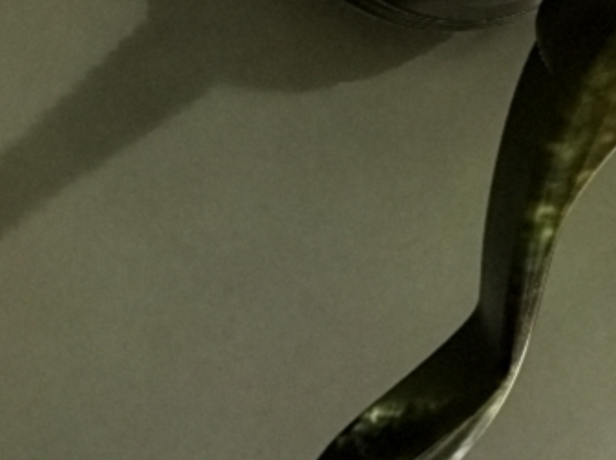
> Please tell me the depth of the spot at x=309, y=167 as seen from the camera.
It's roughly 0.287 metres from the lens.
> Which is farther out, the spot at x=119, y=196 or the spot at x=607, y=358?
The spot at x=607, y=358 sits farther back.
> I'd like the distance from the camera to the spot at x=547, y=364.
0.354 metres or so.
